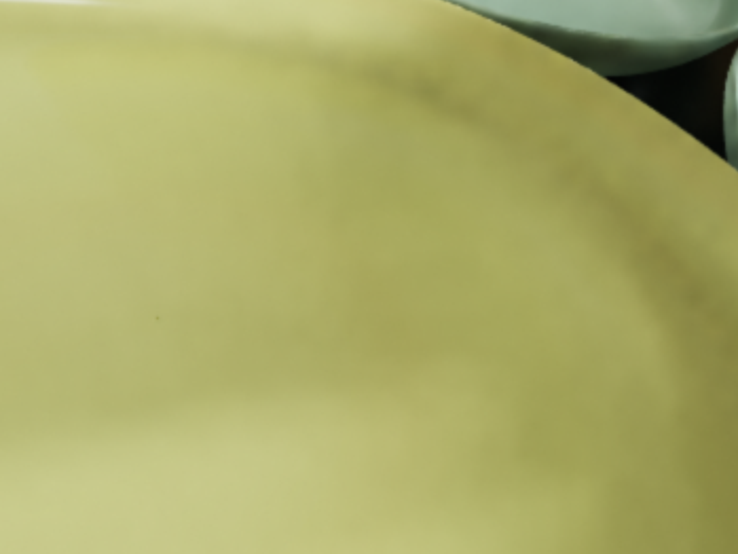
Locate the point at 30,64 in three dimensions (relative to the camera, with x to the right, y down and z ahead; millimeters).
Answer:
(-56, -38, 87)

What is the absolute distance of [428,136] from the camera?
84 millimetres

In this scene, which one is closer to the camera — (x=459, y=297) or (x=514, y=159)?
(x=459, y=297)

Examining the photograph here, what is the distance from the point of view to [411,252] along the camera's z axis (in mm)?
63

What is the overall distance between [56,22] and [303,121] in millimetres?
51

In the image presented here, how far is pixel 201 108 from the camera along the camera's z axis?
0.08 m

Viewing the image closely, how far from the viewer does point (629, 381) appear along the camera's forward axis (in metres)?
0.05

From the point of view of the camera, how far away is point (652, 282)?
62 millimetres

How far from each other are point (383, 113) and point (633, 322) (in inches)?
2.62

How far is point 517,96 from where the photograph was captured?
0.08 metres

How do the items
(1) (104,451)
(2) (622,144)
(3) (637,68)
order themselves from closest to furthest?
(1) (104,451) → (2) (622,144) → (3) (637,68)

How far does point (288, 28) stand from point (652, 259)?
96 mm

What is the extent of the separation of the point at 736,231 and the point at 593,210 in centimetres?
2.6

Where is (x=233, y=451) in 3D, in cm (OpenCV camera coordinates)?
(-1.2, 1.7, 4.7)

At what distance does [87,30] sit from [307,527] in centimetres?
10.1

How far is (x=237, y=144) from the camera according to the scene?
0.08 metres

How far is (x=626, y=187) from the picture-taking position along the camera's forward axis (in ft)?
0.23

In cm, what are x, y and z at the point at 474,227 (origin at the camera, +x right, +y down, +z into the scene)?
(2.0, -0.9, 6.8)

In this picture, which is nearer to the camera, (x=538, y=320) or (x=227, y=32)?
(x=538, y=320)

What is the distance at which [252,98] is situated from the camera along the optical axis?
0.09 metres

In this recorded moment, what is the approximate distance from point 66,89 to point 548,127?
3.54 inches

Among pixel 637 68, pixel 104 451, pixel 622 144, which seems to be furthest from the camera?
pixel 637 68

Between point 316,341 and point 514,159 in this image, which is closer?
point 316,341
